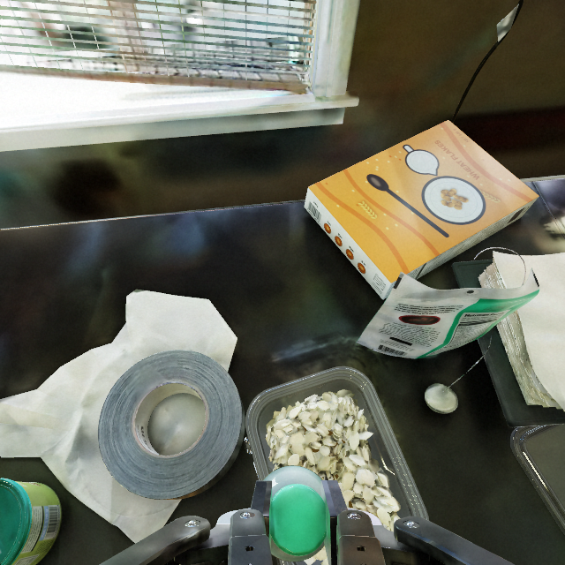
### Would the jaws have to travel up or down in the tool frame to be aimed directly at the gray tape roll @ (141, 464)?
down

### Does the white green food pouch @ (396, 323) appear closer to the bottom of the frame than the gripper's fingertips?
no

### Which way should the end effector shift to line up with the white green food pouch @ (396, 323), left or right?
right

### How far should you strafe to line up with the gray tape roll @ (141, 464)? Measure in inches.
5.9 in left

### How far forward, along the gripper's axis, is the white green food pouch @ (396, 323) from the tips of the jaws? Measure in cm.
22.5 cm

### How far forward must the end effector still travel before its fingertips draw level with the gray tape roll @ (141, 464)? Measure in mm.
232 mm

